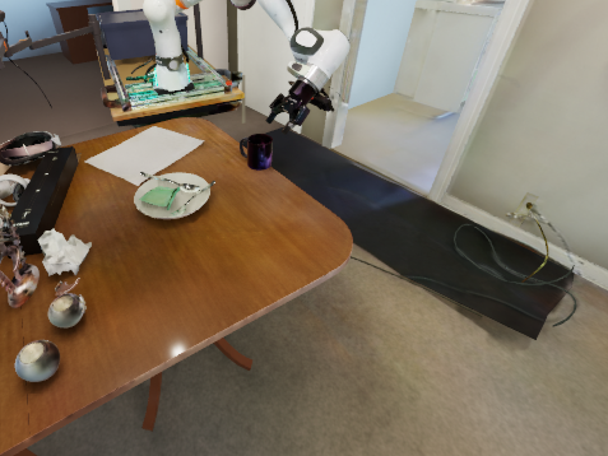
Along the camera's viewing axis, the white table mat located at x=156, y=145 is 45.2 inches out.
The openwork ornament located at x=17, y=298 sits 23.8 inches from the camera.
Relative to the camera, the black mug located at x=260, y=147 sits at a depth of 40.5 inches.
